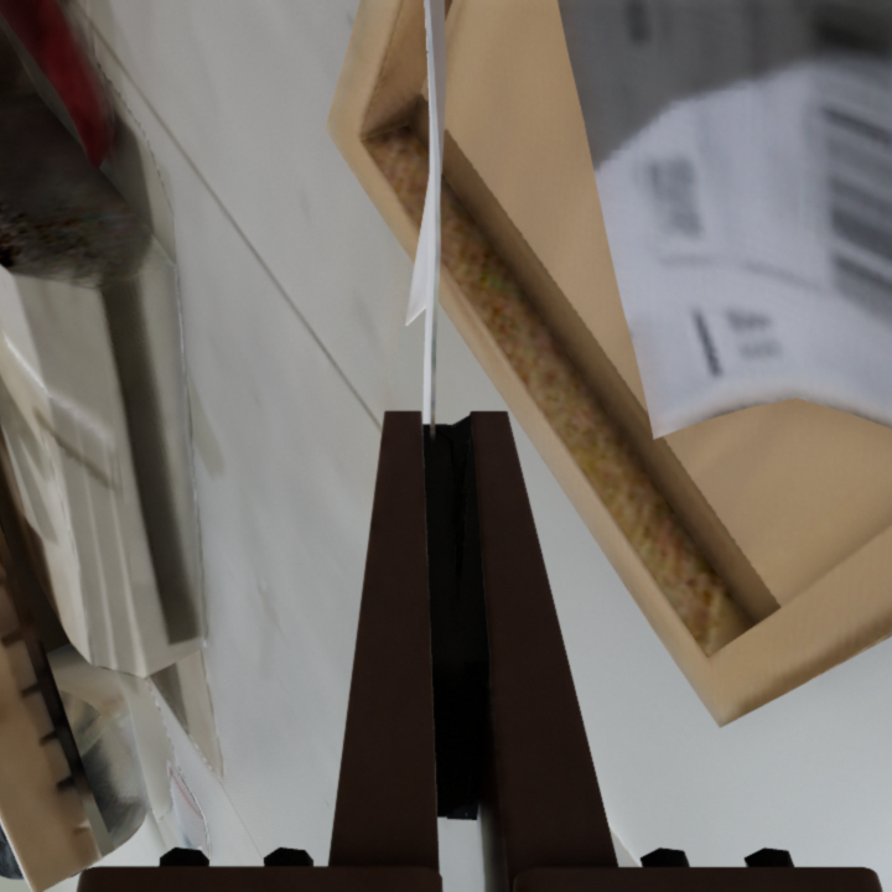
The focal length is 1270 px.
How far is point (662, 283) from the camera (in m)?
0.214
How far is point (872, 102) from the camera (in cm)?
15.9
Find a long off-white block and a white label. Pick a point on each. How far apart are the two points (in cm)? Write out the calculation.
Long off-white block: at (98, 545), depth ≈ 68.6 cm
White label: at (812, 185), depth ≈ 17.6 cm
Gap in the image plane ≈ 23.0 cm
Depth gap = 68.6 - 17.6 = 51.0 cm
Straight-line distance = √(gap in the image plane² + depth gap²) = √(23.0² + 51.0²) = 55.9 cm
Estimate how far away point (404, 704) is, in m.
0.113
